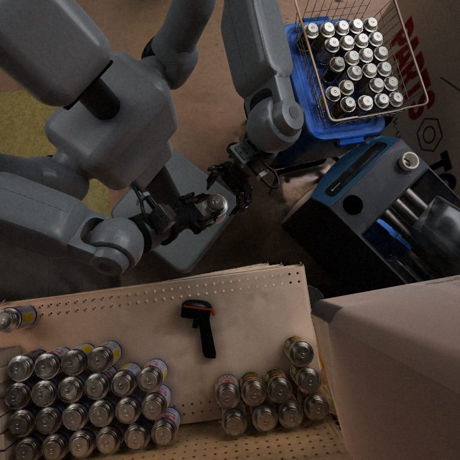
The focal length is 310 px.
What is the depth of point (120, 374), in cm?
81.9
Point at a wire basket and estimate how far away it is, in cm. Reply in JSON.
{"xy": [296, 6], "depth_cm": 122.4}
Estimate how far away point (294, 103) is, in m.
0.529
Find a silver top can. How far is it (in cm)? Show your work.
Location: (16, 366)
Opposite edges: (23, 353), (34, 375)
Apparent span = √((34 − 23)² + (375 − 353)²) = 25 px
Actual span ≈ 6.6 cm
Distance = focal length × actual span / apparent span = 310 × 6.6 / 25 = 81.8 cm
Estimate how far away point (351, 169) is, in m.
1.390
